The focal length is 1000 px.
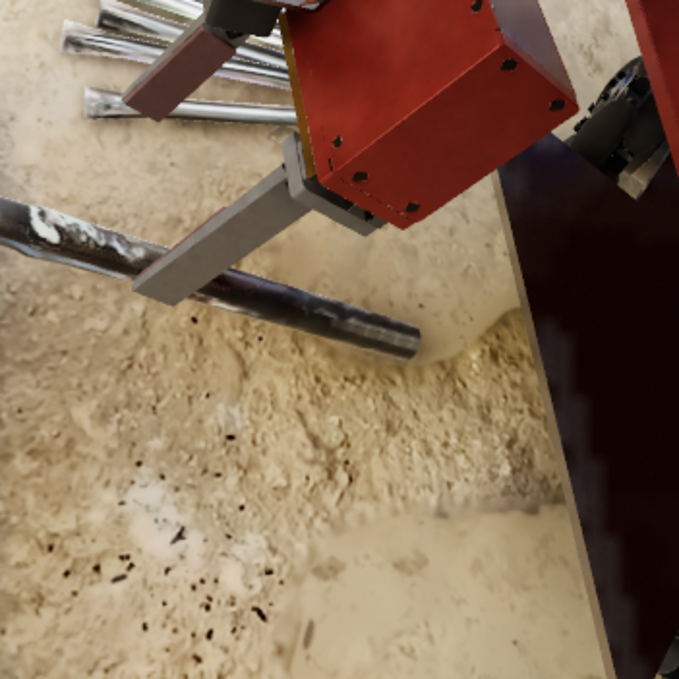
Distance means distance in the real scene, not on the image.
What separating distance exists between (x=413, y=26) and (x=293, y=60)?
0.198 feet

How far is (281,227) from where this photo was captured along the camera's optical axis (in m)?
0.369

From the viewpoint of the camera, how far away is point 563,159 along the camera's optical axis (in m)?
0.512

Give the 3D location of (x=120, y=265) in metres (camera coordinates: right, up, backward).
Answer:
(-0.102, 0.035, -0.473)

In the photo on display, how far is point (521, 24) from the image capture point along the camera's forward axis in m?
0.298

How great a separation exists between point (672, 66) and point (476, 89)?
120 millimetres

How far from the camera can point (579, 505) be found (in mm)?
445

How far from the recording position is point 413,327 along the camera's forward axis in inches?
22.71

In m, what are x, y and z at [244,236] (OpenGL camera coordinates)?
(-0.035, 0.038, -0.371)

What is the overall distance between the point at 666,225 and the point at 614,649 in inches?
8.54

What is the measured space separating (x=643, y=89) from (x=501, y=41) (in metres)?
0.287

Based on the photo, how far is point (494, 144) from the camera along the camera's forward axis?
1.016 ft

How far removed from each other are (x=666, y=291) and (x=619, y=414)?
0.076 meters

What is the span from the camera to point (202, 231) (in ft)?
1.215

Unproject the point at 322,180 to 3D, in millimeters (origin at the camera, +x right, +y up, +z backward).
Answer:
(-5, 50, -313)

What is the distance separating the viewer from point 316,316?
53.5 centimetres

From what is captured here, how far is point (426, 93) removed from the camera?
0.952 feet
